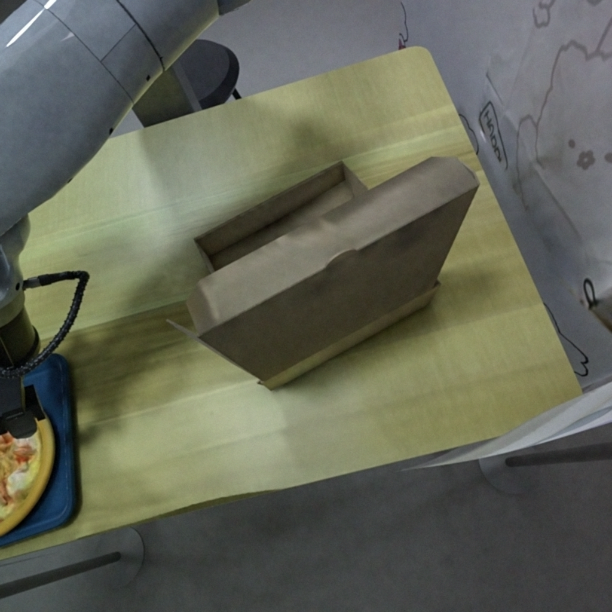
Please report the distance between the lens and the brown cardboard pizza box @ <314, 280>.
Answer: 28.3 cm
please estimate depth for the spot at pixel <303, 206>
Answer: 59.2 cm
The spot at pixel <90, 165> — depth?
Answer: 70.0 cm
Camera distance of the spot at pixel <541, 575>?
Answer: 97.7 cm
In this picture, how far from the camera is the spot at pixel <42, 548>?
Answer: 47.0 cm
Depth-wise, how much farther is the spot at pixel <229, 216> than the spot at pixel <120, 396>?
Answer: 8.3 cm
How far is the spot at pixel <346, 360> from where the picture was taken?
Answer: 49.7 cm
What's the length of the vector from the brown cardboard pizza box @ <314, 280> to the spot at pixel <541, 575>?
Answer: 111.0 cm
